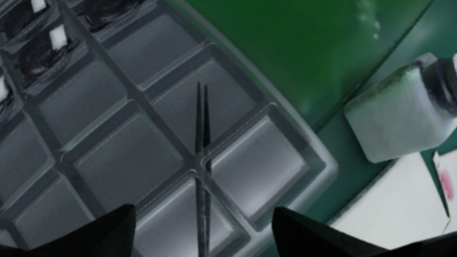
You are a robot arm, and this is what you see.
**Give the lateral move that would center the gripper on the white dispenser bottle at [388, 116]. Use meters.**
0.122 m to the right.

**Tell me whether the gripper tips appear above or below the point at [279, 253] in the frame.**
Above.

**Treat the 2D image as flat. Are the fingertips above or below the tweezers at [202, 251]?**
Above.

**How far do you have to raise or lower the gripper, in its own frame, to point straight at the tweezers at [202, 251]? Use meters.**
0.032 m down.

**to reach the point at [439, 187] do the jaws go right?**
Yes.

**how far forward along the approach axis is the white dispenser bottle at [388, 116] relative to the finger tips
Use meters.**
0.035 m.

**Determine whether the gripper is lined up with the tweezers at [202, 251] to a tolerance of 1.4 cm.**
No.

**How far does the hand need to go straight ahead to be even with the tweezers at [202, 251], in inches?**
0.7 in.

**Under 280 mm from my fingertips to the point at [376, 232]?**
Yes.

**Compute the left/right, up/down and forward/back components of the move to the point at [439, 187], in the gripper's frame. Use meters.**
0.236 m to the right / 0.022 m down / 0.052 m forward.

